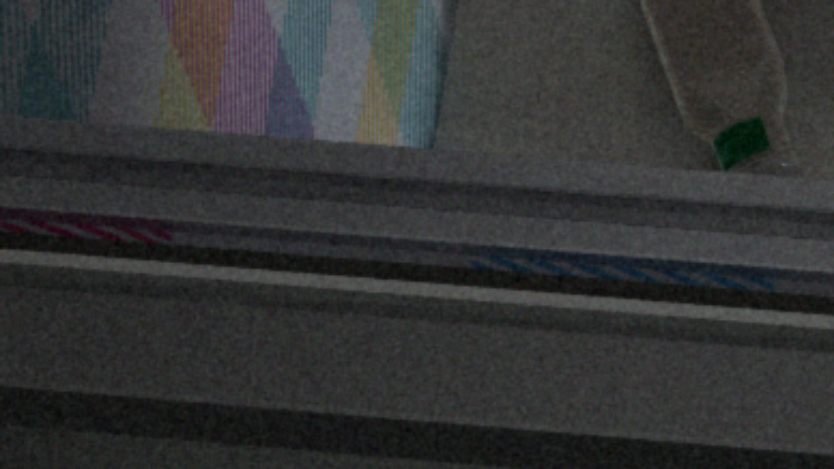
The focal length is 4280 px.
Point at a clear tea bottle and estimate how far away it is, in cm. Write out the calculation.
Location: (697, 20)
Edges: (668, 79), (774, 40)
Size in pixels = sqrt((774 - 668)^2 + (79 - 40)^2) = 113 px
Real size: about 5.9 cm
Distance from the camera = focal length * real size / size in pixels = 4280 * 5.9 / 113 = 223.5 cm
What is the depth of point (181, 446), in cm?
126.7
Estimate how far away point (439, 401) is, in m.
1.130
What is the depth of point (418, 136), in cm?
224.4
